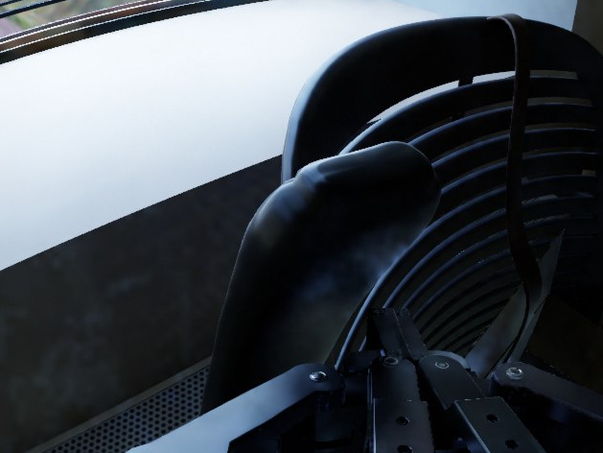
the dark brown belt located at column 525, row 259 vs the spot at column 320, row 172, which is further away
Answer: dark brown belt located at column 525, row 259
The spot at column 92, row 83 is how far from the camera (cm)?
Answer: 54.0
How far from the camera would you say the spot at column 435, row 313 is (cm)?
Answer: 47.0
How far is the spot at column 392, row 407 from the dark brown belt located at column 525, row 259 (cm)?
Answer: 37.3
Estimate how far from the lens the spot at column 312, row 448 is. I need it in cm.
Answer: 11.5
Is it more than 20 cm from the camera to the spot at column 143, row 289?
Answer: yep
